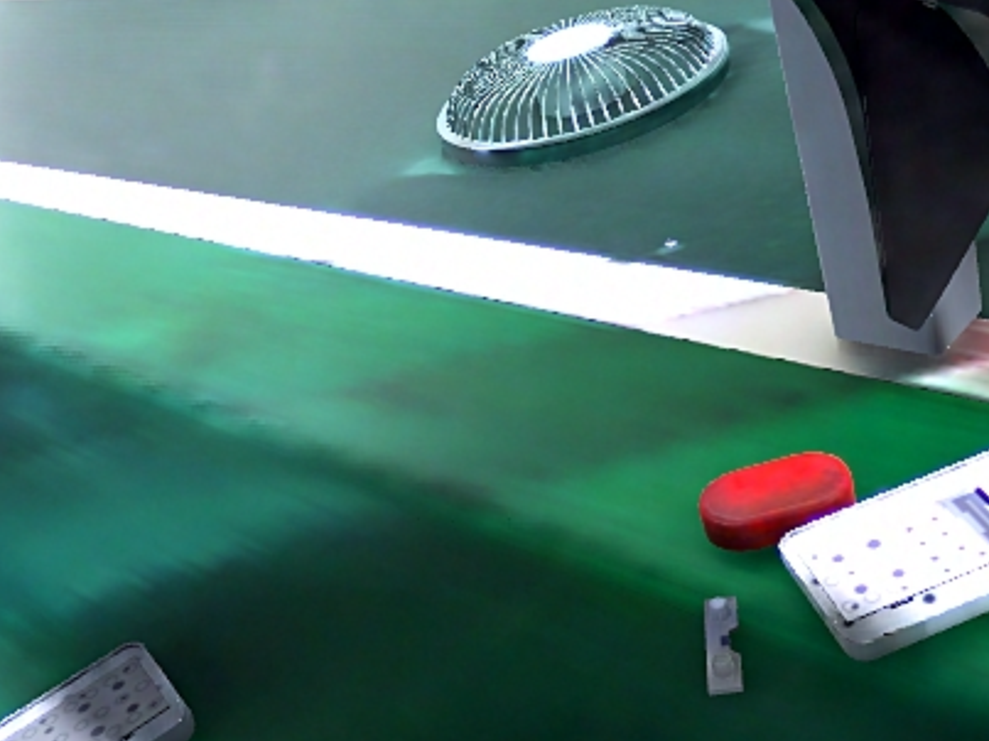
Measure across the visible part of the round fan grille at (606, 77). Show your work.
True size ≈ 21.0 cm
Edge pixels: (439, 133), (726, 37)
Size in the image = sqrt((726 - 439)^2 + (133 - 37)^2) = 303 px
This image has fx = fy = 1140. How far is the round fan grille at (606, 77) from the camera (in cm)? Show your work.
Depth = focal length * true size / size in the image = 1140 * 21.0 / 303 = 79.0 cm
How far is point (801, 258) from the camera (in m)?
0.564
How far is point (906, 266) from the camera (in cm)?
34.0
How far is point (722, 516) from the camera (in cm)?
40.2
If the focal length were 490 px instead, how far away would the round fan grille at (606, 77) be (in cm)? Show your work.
Depth = focal length * true size / size in the image = 490 * 21.0 / 303 = 34.0 cm
